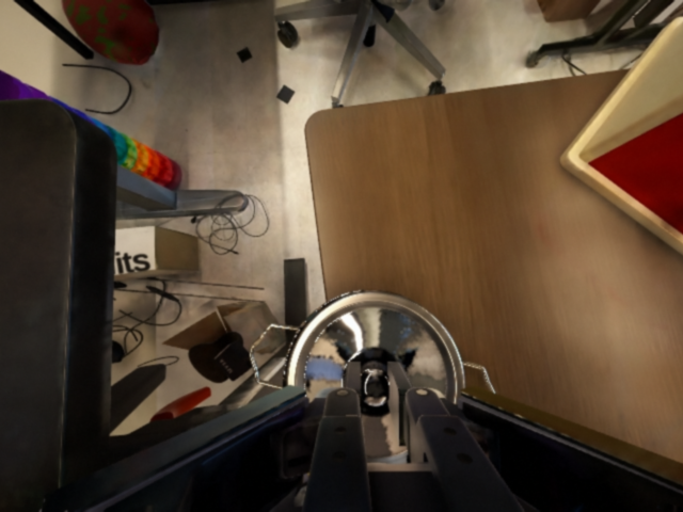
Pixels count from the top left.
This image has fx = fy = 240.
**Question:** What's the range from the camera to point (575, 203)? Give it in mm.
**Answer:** That's 166 mm.

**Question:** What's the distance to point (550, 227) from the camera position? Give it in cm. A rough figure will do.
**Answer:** Close to 17 cm.

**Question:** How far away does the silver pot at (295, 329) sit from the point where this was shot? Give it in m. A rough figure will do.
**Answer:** Somewhere near 0.15 m.

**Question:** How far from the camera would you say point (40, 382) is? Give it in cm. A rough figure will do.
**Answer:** It's roughly 10 cm from the lens.

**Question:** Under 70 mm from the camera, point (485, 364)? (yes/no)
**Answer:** No

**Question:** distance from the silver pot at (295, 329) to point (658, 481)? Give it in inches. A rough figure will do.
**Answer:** Estimated: 5 in.

